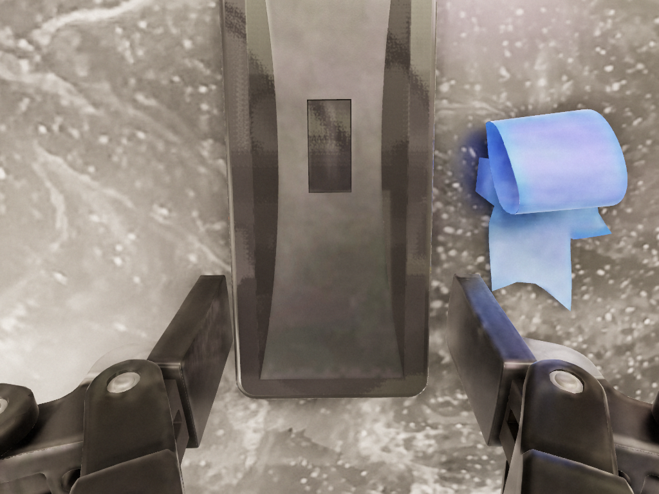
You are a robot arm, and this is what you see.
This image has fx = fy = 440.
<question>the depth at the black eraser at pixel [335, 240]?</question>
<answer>Its depth is about 4.1 inches.</answer>
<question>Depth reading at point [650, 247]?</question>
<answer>I'd estimate 5.2 inches.</answer>
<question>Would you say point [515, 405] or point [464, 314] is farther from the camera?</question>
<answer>point [464, 314]</answer>
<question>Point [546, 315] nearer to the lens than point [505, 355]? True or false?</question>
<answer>False.</answer>
